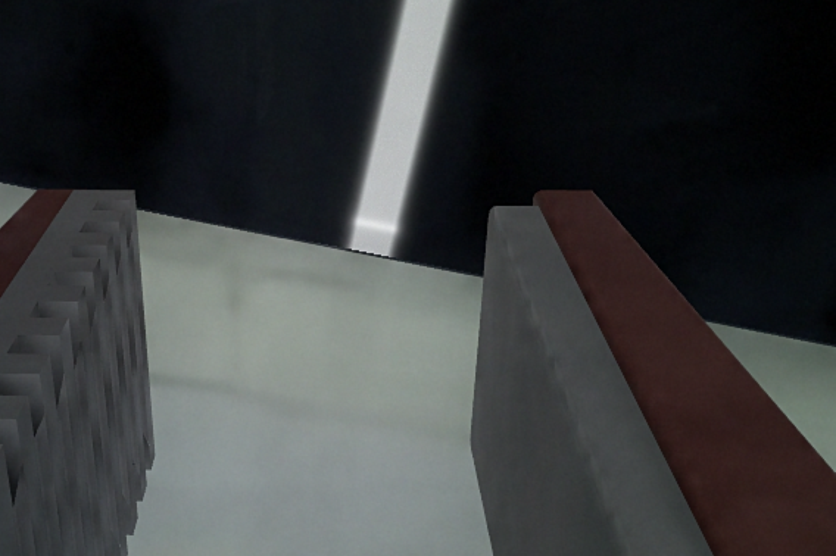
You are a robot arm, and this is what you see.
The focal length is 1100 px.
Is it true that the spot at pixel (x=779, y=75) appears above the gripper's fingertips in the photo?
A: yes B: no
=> A
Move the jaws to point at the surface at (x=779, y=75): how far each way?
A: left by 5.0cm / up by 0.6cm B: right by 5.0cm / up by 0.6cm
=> B
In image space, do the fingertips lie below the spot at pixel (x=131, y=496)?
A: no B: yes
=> A
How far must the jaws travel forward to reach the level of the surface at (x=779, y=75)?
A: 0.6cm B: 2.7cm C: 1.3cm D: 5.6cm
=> D
